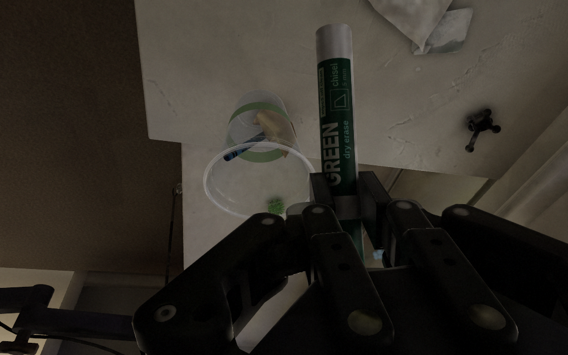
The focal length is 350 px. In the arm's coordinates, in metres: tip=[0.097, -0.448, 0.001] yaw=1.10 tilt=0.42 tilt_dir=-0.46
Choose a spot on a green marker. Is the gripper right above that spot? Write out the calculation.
Green marker: pixel (330, 64)
Where the gripper would land: (337, 185)
Error right in the image ≈ -0.002 m
Error up in the image ≈ 0.050 m
Image right, in the arm's axes = (cos(yaw), sin(yaw)) = (cos(1.10), sin(1.10)) = (0.454, 0.891)
Image up, in the arm's axes = (-sin(yaw), cos(yaw)) = (-0.891, 0.454)
Move = error right × image right + error up × image up = -0.002 × (0.454, 0.891) + 0.050 × (-0.891, 0.454) = (-0.045, 0.021) m
New position = tip + move = (0.097, -0.448) + (-0.045, 0.021) = (0.052, -0.427) m
Length of the move = √((-0.045)² + 0.021²) = 0.050 m
Lined up (within 0.02 m)? 0.050 ≥ 0.02, so no
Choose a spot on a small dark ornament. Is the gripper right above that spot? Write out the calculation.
Small dark ornament: pixel (485, 120)
Where the gripper would land: (337, 185)
Error right in the image ≈ 0.195 m
Error up in the image ≈ -0.103 m (measured parallel to the ground, though from here the point appears above the landing spot)
Image right, in the arm's axes = (cos(yaw), sin(yaw)) = (cos(1.10), sin(1.10)) = (0.454, 0.891)
Image up, in the arm's axes = (-sin(yaw), cos(yaw)) = (-0.891, 0.454)
Move = error right × image right + error up × image up = 0.195 × (0.454, 0.891) + (-0.103) × (-0.891, 0.454) = (0.180, 0.127) m
New position = tip + move = (0.097, -0.448) + (0.180, 0.127) = (0.277, -0.321) m
Length of the move = √(0.180² + 0.127²) = 0.220 m
Lined up (within 0.02 m)? 0.220 ≥ 0.02, so no
